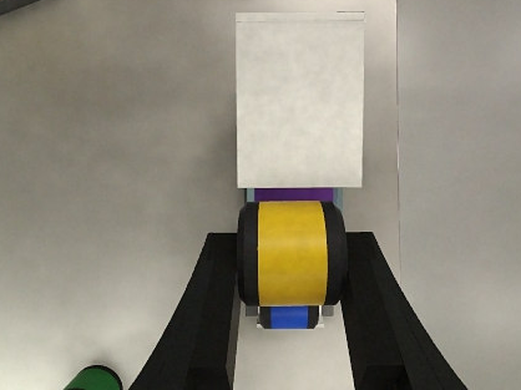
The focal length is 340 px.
> Tell me if the yellow cylinder at [271, 244] would slide into a 1 in opening without touching the sides. Answer yes or no.
no
> Please estimate how far the yellow cylinder at [271, 244] lies from the holder at [277, 85]. In inches, please. Just the number.
2.2
